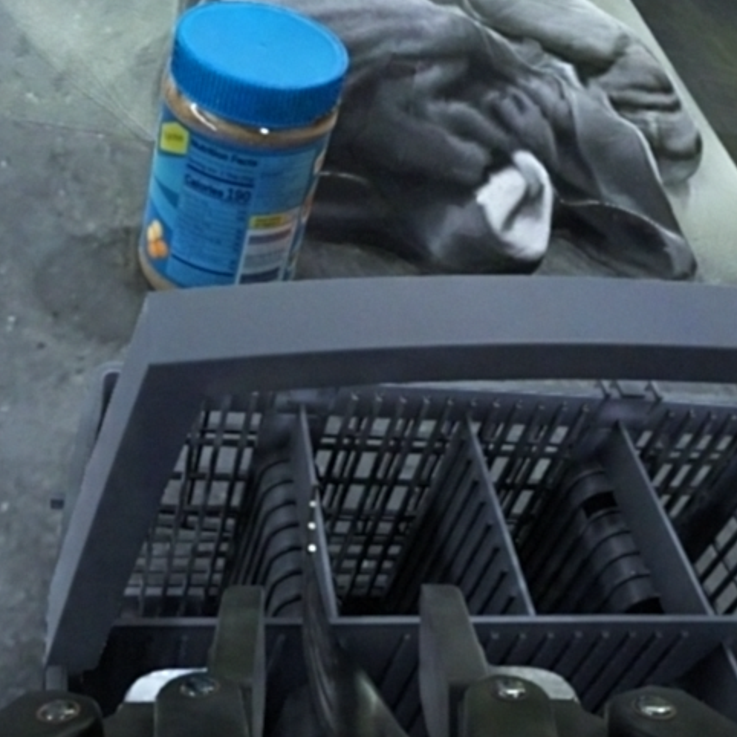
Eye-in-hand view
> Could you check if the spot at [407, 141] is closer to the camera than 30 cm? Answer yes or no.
no
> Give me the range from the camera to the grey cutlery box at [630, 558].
The camera is 30.2 cm from the grey cutlery box at [630, 558].
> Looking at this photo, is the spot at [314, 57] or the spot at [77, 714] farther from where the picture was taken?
The spot at [314, 57] lies farther out.
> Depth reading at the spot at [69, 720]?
The depth is 13.7 cm.
